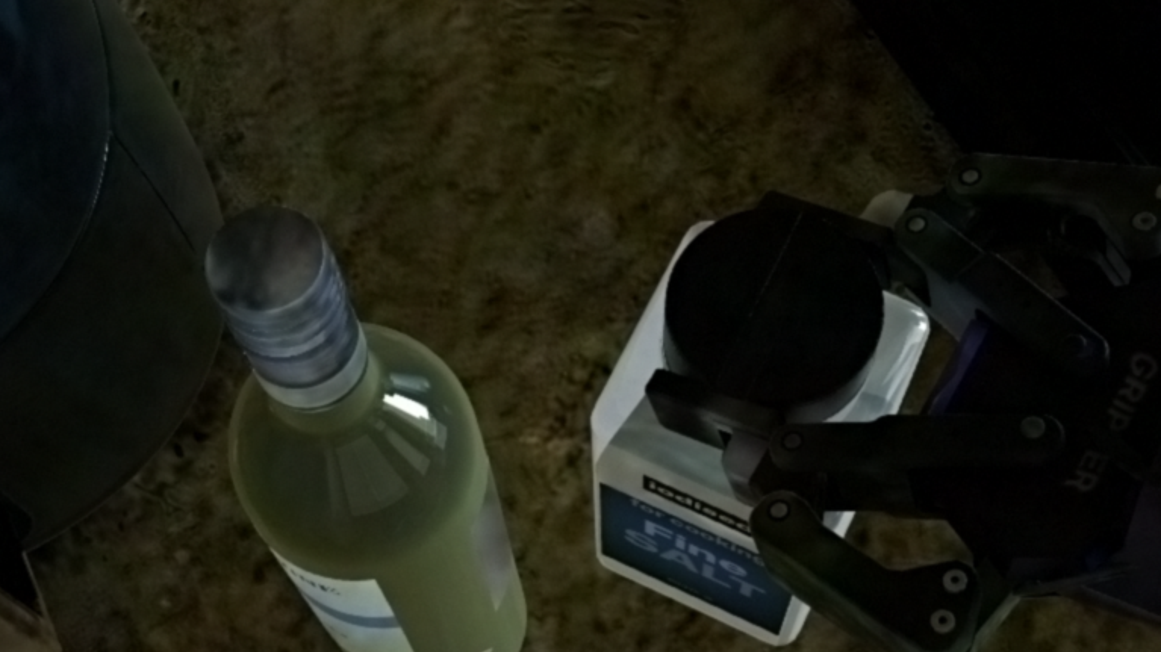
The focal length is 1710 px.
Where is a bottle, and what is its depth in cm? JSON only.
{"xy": [333, 506], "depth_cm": 46.8}
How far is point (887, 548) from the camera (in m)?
0.677
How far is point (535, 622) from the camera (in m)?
0.677
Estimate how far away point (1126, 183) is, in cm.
41.7
